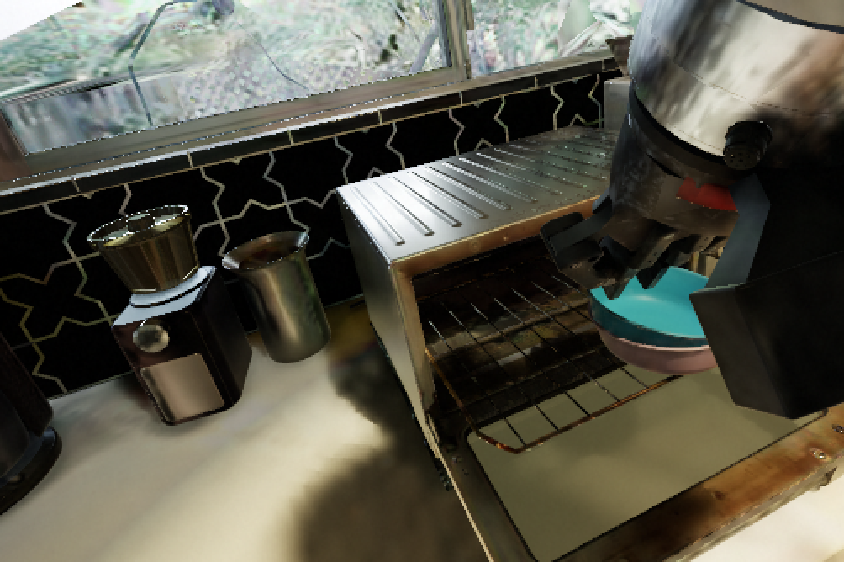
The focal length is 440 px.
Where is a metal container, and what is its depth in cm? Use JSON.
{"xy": [283, 286], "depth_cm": 64.6}
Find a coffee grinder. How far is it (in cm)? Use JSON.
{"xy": [167, 300], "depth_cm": 58.2}
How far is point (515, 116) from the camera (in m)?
0.841
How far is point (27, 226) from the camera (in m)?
0.634
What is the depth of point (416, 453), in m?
0.498
